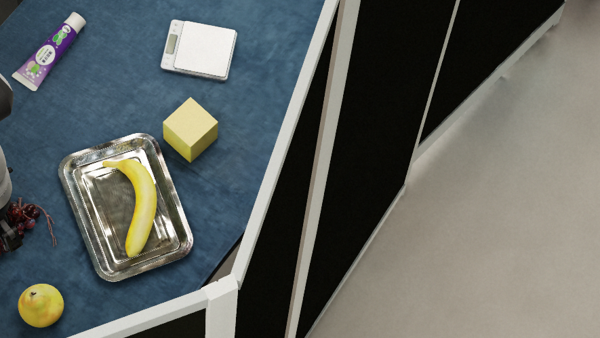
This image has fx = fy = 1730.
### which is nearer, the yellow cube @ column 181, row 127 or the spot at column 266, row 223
The spot at column 266, row 223.

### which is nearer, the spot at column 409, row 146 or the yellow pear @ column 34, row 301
The yellow pear @ column 34, row 301.

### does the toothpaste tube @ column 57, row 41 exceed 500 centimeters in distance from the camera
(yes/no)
No.

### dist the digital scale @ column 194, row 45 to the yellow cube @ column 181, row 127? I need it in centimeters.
20 centimeters.

